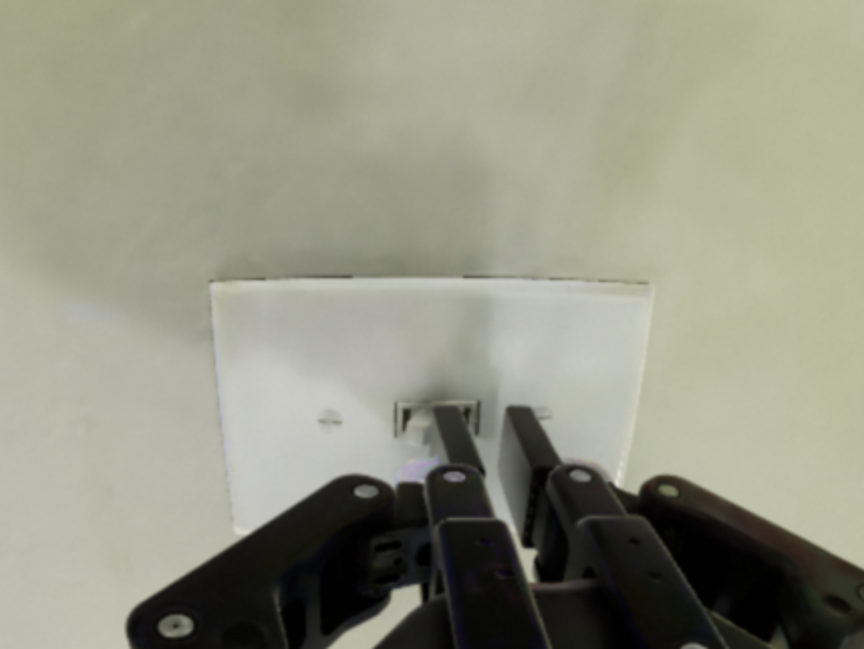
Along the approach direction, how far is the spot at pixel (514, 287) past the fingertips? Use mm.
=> 10 mm
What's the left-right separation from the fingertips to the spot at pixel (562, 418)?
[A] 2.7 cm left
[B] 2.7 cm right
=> B
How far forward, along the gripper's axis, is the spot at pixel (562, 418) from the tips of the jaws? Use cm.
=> 1.1 cm
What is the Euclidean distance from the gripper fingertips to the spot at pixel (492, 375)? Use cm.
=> 1.9 cm
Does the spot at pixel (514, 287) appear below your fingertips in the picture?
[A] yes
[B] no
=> B
